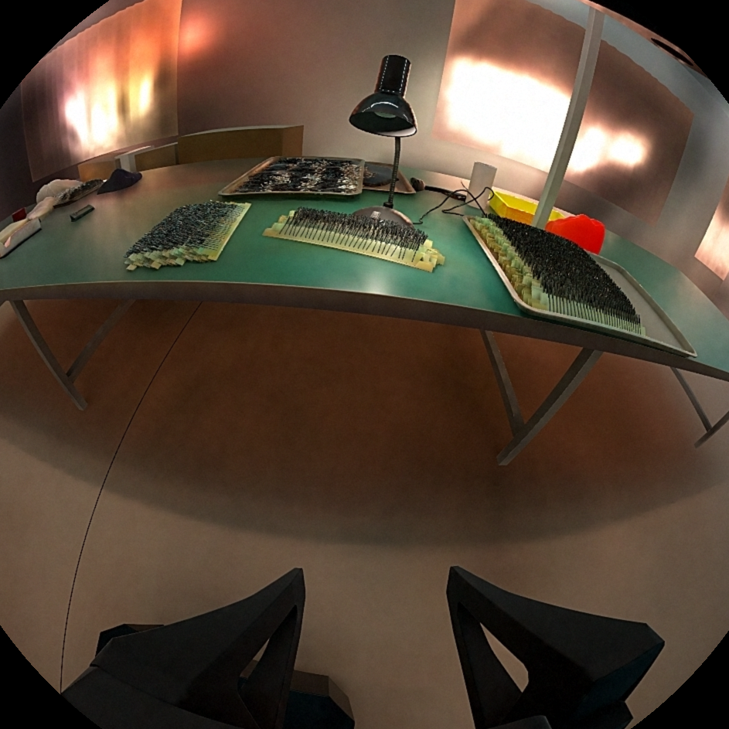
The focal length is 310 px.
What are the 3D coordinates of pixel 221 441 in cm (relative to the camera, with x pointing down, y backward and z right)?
(27.6, -101.3, -51.8)

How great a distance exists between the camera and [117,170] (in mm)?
892

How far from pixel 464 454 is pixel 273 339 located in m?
0.980

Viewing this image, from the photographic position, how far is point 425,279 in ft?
1.535

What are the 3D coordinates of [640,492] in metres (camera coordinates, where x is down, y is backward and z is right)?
(0.611, -0.972, 1.328)

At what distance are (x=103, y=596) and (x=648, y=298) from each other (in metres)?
1.899

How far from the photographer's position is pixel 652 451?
3.745 feet

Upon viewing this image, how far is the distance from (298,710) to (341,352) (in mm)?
1308

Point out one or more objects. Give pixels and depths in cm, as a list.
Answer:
- pale green strip (337, 240): 51.1 cm
- shallow tray (662, 328): 52.6 cm

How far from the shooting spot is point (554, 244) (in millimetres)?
605

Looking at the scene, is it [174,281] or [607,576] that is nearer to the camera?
[174,281]

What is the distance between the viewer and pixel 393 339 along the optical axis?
1.498 meters

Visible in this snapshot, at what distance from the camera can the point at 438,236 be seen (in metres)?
0.618

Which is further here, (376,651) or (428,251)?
(376,651)

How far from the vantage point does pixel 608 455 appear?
1.116m

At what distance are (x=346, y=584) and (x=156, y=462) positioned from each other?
773 mm

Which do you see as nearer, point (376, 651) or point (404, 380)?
point (376, 651)

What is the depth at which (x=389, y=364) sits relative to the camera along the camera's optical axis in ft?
4.516
